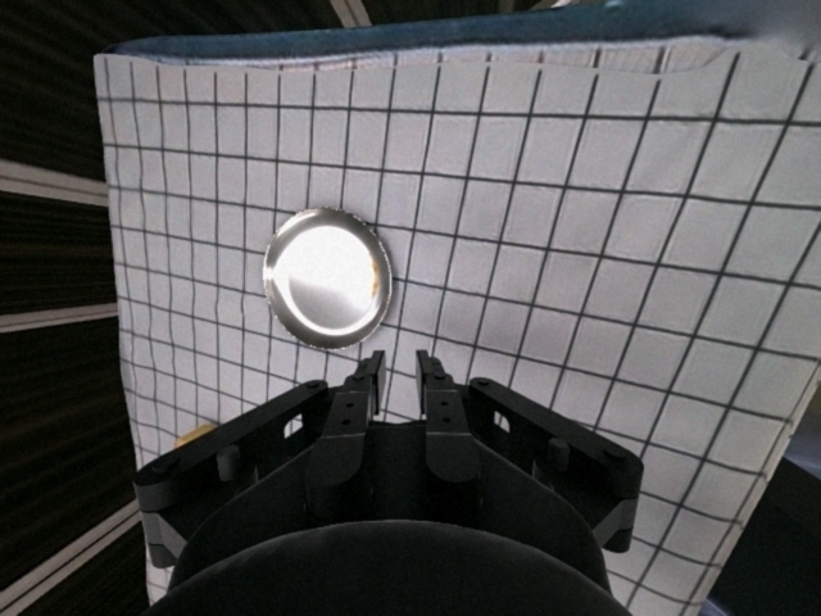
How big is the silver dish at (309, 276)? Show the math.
Physical size ≈ 14.3 cm
Edge pixels: (327, 206), (327, 350)
Size in the image = 350 - 206 = 144 px
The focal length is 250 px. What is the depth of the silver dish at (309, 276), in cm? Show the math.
Distance = focal length · physical size / size in the image = 250 · 14.3 / 144 = 24.8 cm
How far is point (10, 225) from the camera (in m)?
0.417
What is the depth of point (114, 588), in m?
0.619
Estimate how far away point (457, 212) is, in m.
0.218
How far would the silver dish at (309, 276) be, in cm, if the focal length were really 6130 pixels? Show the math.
Distance = focal length · physical size / size in the image = 6130 · 14.3 / 144 = 608.7 cm
